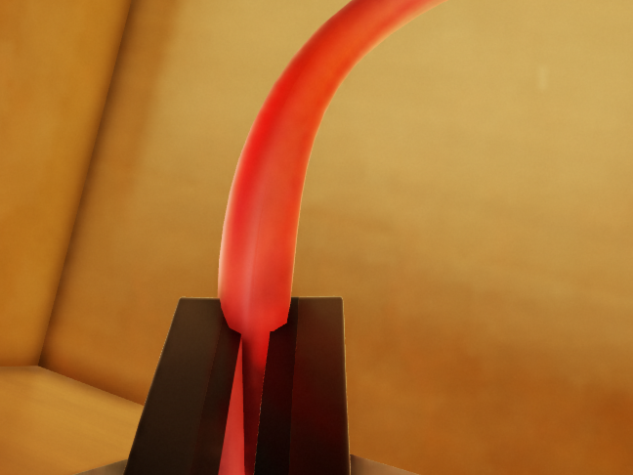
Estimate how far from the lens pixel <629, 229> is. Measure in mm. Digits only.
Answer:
170
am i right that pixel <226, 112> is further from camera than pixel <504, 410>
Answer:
Yes
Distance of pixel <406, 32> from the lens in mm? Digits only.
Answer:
193
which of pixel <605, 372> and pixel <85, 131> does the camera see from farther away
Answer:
pixel <85, 131>
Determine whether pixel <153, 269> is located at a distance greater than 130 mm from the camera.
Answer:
Yes
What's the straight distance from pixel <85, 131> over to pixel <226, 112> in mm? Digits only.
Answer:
36
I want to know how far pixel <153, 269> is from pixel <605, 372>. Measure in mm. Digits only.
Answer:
104
